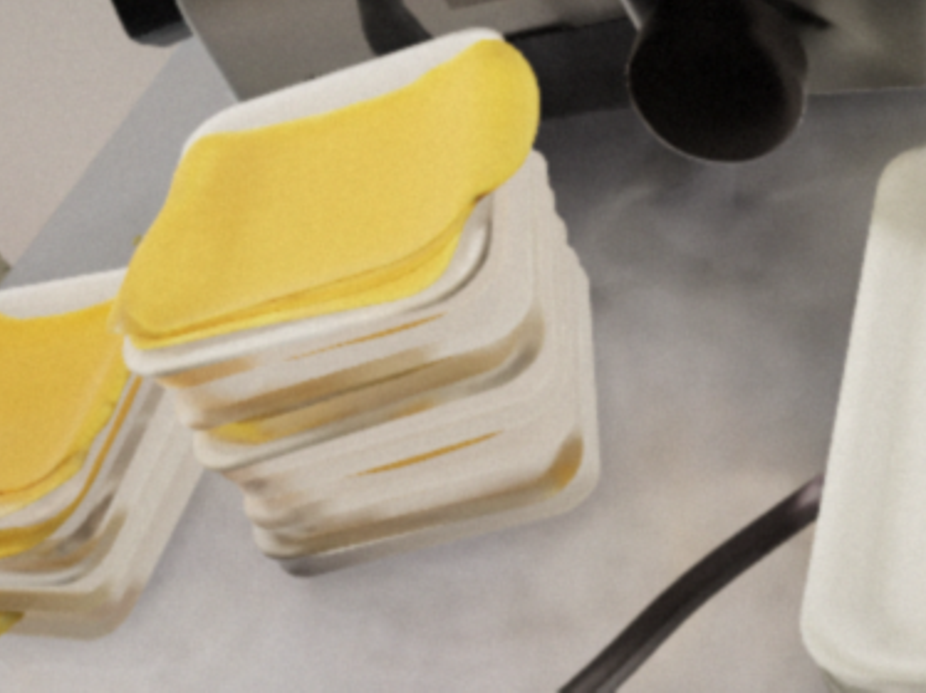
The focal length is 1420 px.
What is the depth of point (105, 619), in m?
0.545
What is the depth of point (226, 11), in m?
0.695
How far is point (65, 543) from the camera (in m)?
0.518
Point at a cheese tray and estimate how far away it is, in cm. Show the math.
Position in the image: (243, 275)
Edge pixels: (123, 275), (534, 139)
Size in pixels = √((534 - 123)² + (275 - 139)²) = 433 px
True size ≈ 14.7 cm
Distance from the camera = focal length · true size / size in pixels = 1420 · 14.7 / 433 = 48.2 cm
